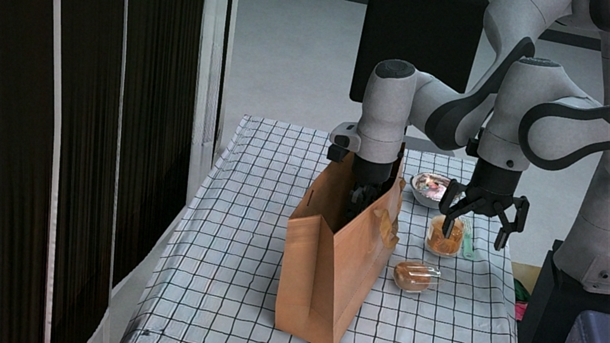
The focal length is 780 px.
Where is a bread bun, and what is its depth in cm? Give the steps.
Position in the image: (419, 276)
Edge pixels: (414, 259), (417, 292)
Span in pixels = sqrt((417 - 414)**2 + (292 - 259)**2) = 33 px
Actual span ~ 7.4 cm
Distance = focal length * actual span / span in pixels = 780 * 7.4 / 33 = 174.9 cm
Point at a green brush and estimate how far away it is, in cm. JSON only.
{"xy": [465, 252], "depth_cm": 181.1}
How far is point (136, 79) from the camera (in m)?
1.98
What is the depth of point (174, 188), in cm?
253.5
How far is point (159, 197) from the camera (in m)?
2.38
